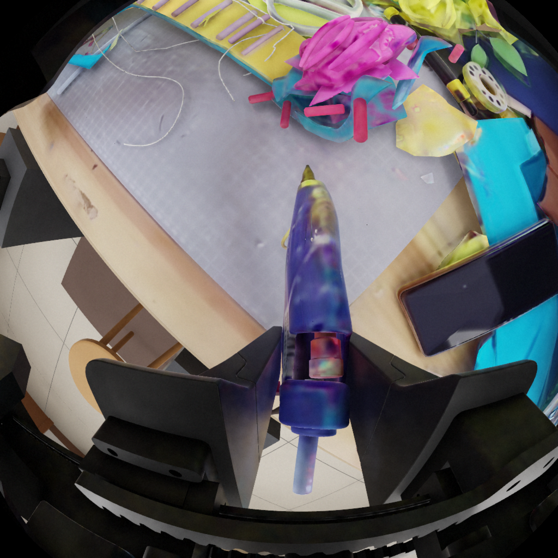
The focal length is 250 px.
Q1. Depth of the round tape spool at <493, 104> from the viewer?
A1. 0.116 m.

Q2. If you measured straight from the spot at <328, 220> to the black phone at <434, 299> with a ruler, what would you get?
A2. 0.134 m.

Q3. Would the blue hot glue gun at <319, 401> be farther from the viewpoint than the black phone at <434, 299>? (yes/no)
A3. No.

